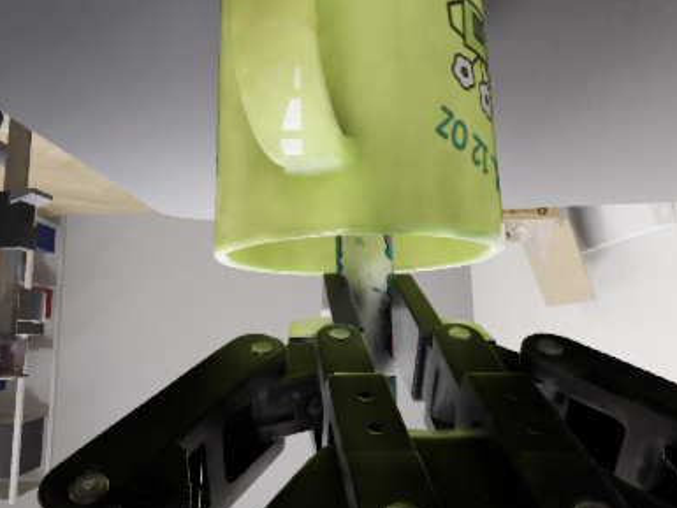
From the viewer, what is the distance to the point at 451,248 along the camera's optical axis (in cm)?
19.0

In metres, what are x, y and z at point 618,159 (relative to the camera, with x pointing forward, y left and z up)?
(0.399, -0.191, 0.066)

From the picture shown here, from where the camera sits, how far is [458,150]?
0.138 m

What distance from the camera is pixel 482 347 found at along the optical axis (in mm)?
127

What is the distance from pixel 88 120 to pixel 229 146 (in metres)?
0.182

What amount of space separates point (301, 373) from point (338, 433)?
0.105 feet

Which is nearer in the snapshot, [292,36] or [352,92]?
[292,36]

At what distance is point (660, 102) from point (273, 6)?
27.6 centimetres

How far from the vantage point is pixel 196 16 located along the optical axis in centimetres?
20.0

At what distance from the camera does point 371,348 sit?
0.161m

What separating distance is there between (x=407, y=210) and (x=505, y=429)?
5.4cm

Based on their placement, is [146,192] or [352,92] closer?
[352,92]

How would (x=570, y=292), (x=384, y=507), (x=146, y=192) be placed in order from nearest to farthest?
1. (x=384, y=507)
2. (x=146, y=192)
3. (x=570, y=292)

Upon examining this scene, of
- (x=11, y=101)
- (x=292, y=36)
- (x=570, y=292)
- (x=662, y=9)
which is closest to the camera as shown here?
(x=292, y=36)

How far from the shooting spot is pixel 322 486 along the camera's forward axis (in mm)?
86

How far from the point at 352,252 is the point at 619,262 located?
1886 millimetres

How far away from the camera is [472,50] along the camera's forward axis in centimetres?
15.0

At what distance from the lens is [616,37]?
0.236 m

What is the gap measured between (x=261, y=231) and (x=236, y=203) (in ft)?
0.044

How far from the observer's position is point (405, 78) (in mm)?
135

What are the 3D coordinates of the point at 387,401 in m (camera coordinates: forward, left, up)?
(0.097, -0.008, -0.026)

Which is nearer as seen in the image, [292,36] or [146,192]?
[292,36]

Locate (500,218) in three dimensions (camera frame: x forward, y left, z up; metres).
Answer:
(0.150, -0.042, 0.009)
